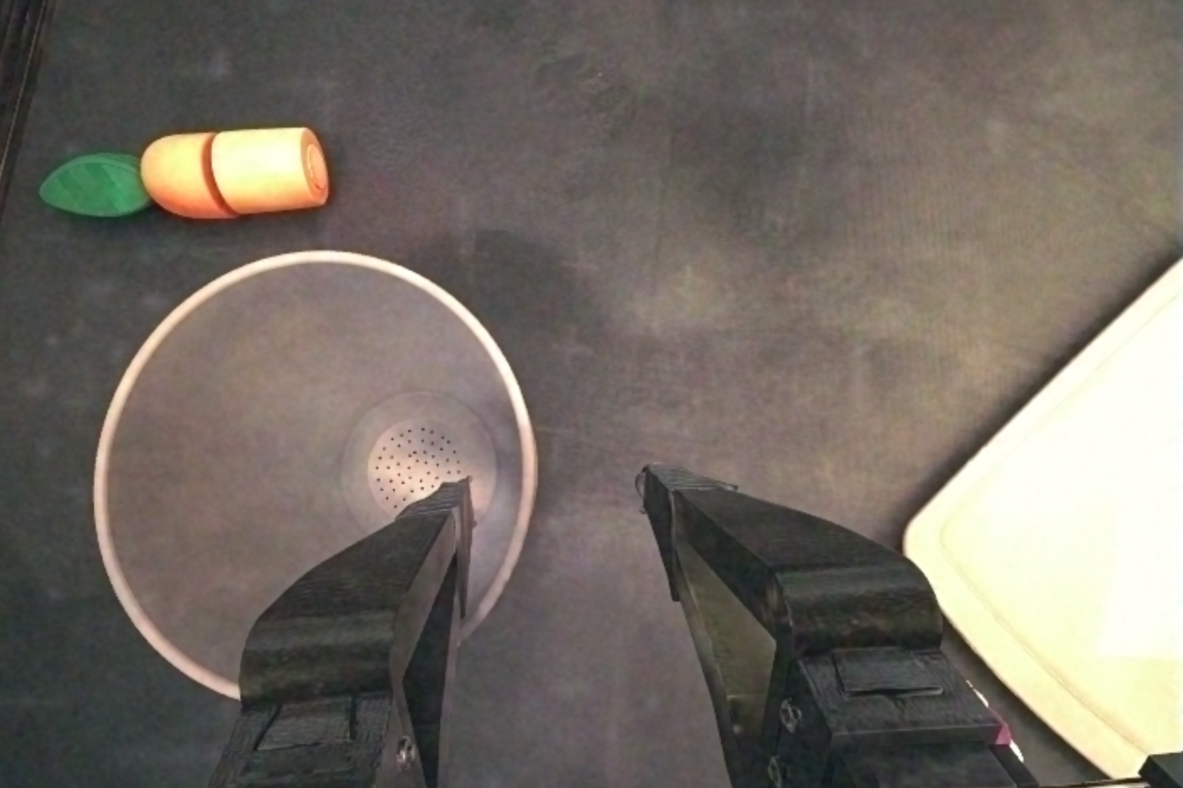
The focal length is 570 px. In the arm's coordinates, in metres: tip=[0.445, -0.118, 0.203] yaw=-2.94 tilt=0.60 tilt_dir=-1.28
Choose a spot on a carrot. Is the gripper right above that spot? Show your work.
Carrot: pixel (200, 163)
Spot straight below the gripper: (566, 477)
Offset right in the picture: about -0.151 m
Offset up in the picture: about 0.147 m
Picture right, in the arm's axes = (cos(yaw), sin(yaw)) = (cos(-2.94), sin(-2.94)) = (-0.980, -0.200)
Picture up, in the arm's axes = (-sin(yaw), cos(yaw)) = (0.200, -0.980)
Move = offset right * picture right + offset up * picture up = -0.151 * (-0.980, -0.200) + 0.147 * (0.200, -0.980) = (0.177, -0.114) m
Target = tip + move = (0.445, -0.118) + (0.177, -0.114) = (0.622, -0.232) m
Distance to move = sqrt(0.177^2 + (-0.114)^2) = 0.211 m
Lined up (within 0.02 m)? 0.211 >= 0.02, so no
